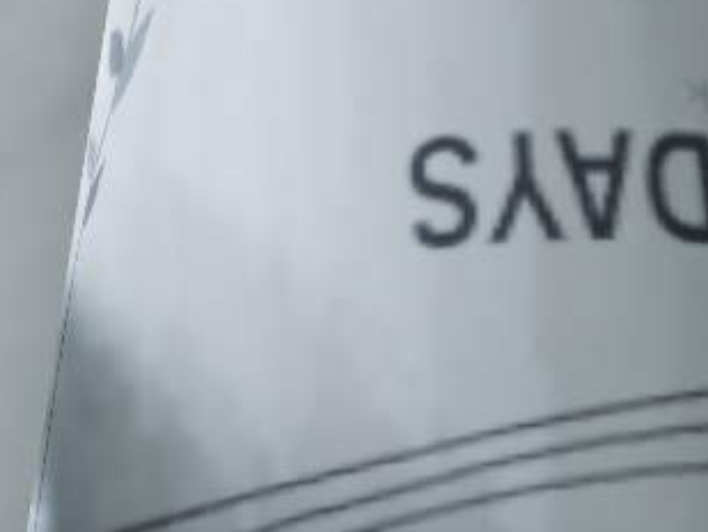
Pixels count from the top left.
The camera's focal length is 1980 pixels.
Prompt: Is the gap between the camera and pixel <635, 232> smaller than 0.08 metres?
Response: no

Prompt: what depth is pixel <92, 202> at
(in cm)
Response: About 12.1 centimetres from the camera.

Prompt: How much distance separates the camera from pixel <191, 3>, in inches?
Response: Roughly 4.6 inches from the viewpoint.

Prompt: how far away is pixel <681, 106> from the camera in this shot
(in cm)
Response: Around 10.5 centimetres.

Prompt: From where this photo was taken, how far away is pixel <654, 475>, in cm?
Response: It's about 9.4 centimetres away.

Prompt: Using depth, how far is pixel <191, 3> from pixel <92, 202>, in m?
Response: They're about 0.014 metres apart.

